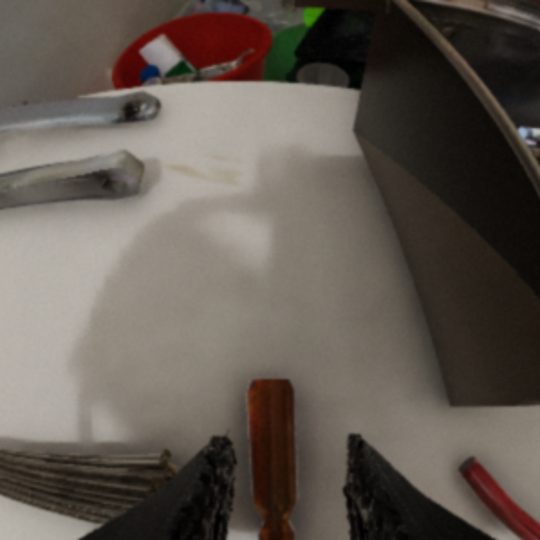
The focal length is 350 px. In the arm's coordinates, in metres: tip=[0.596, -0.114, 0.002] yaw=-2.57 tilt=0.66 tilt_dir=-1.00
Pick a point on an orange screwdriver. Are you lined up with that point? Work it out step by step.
Orange screwdriver: pixel (273, 398)
Going straight down, the gripper lands at: (288, 445)
Offset right in the image ≈ -0.005 m
Offset up in the image ≈ 0.016 m
Image right, in the arm's axes = (cos(yaw), sin(yaw)) = (cos(-2.57), sin(-2.57)) = (-0.841, -0.541)
Image up, in the arm's axes = (-sin(yaw), cos(yaw)) = (0.541, -0.841)
Move = offset right × image right + offset up × image up = -0.005 × (-0.841, -0.541) + 0.016 × (0.541, -0.841) = (0.013, -0.011) m
New position = tip + move = (0.596, -0.114) + (0.013, -0.011) = (0.609, -0.125) m
Distance to move = √(0.013² + (-0.011)²) = 0.017 m
Lined up (within 0.02 m)? 0.017 < 0.02, so yes
